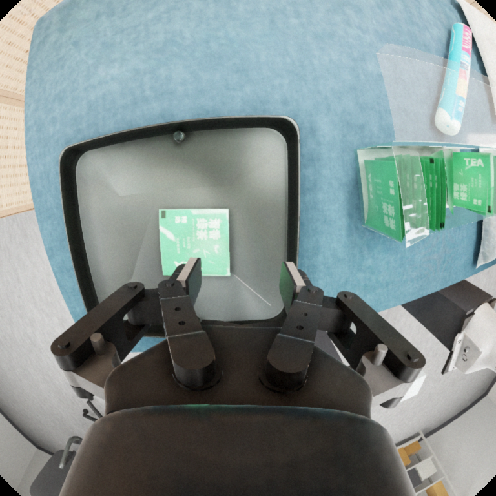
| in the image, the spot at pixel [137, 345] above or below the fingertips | Below. |
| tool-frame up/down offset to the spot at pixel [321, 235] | Down 1.3cm. |
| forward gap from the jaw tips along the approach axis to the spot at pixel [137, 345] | 13.2cm. |
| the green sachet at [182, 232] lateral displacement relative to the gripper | Left 7.4cm. |
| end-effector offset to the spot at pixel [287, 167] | Right 5.4cm, then up 7.3cm, then forward 13.7cm. |
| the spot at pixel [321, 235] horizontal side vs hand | Right. |
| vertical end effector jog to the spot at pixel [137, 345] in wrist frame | Down 20.0cm. |
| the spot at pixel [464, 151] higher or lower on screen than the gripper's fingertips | Higher. |
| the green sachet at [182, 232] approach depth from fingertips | 13.2cm. |
